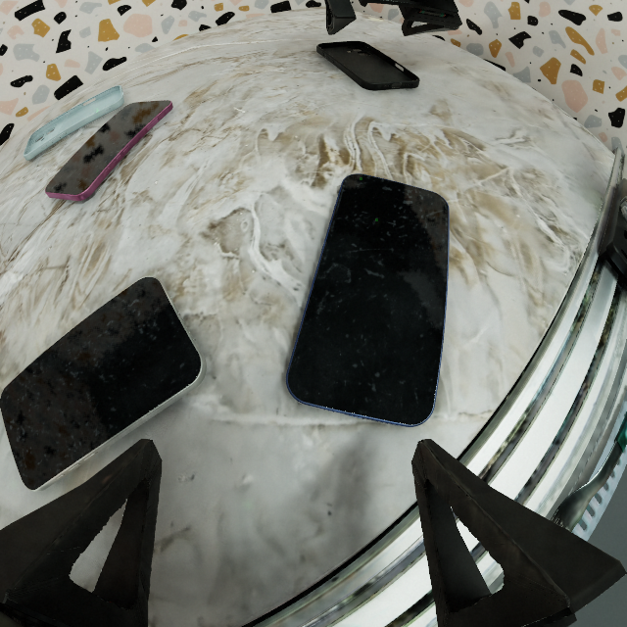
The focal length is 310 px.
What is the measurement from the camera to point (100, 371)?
133 millimetres

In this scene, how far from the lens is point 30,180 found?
214 millimetres

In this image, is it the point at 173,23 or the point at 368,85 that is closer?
the point at 368,85

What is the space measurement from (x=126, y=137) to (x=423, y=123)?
10.83 inches

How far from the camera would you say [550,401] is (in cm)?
13.9

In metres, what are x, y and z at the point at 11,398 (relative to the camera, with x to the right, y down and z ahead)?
(-0.189, 0.053, 0.120)

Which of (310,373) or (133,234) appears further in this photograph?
(133,234)

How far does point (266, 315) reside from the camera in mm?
157

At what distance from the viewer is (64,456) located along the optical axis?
113 mm

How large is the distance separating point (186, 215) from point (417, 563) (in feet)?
0.794

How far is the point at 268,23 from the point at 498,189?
535mm

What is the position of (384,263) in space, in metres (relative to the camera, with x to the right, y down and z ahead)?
(0.038, -0.027, 0.160)

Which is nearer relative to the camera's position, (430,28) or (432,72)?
(430,28)

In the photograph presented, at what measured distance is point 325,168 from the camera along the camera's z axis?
20.1cm

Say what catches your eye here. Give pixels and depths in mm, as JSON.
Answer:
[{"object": "black phone case", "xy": [384, 74], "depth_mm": 273}, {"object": "dark phone", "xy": [128, 123], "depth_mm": 224}, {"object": "light blue phone case", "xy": [109, 100], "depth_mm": 268}]

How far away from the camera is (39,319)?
0.152 metres

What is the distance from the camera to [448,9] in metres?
0.163

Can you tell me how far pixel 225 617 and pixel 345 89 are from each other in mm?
421
